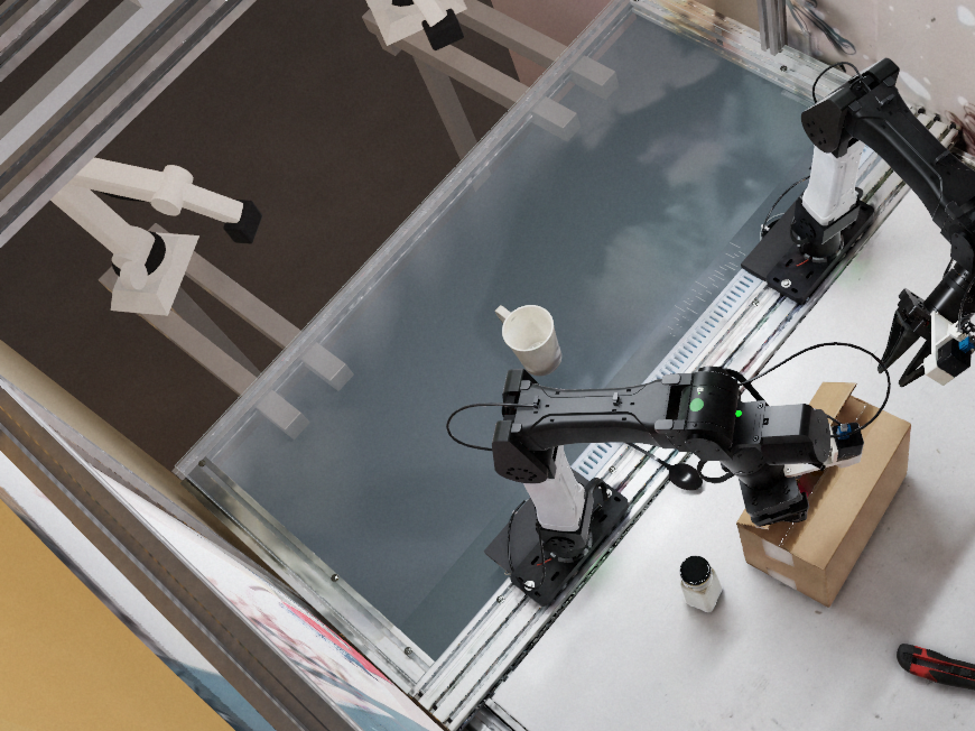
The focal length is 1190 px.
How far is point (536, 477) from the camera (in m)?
1.377
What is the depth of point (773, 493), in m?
1.340
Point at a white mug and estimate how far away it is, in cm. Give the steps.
Location: (530, 343)
Edges: (521, 307), (541, 375)
Size in the image = sqrt((541 - 521)**2 + (375 - 307)**2) = 71 px
Physical size ~ 11.5 cm
Distance from the camera = focal length * physical size / size in the image = 1190 * 11.5 / 71 = 192.7 cm
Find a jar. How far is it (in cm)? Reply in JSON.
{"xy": [706, 603], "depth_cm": 163.0}
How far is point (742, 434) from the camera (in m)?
1.245
